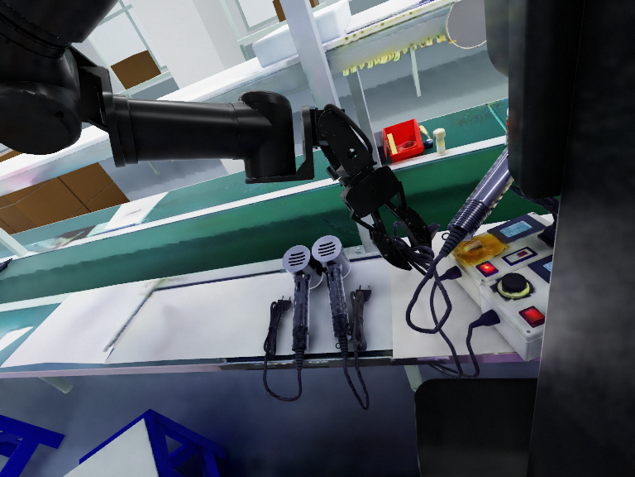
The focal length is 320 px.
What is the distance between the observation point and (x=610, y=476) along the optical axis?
0.675ft

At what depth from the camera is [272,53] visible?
0.601m

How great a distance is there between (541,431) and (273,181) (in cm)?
45.2

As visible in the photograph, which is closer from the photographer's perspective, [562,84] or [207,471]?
[562,84]

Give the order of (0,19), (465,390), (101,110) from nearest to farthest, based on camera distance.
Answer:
1. (0,19)
2. (101,110)
3. (465,390)

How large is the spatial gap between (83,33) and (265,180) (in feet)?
0.755

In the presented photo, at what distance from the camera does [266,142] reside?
16.86 inches

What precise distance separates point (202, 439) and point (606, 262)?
139.1 centimetres

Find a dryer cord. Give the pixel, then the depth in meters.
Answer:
[442,289], 0.434 meters

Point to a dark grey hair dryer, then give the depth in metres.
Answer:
[476,217], 0.399 metres

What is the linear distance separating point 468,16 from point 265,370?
0.705 meters

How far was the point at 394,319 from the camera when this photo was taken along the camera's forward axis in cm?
62.7

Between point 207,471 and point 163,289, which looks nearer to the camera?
point 163,289

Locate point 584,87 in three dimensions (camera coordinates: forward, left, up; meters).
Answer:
(0.159, -0.134, 0.075)

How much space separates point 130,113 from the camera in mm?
347

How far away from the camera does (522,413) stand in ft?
2.684

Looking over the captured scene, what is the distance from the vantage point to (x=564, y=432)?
28.8 centimetres

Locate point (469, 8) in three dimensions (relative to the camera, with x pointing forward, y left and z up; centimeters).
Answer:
(48.8, -23.3, 35.3)

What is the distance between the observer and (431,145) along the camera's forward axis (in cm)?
110.4
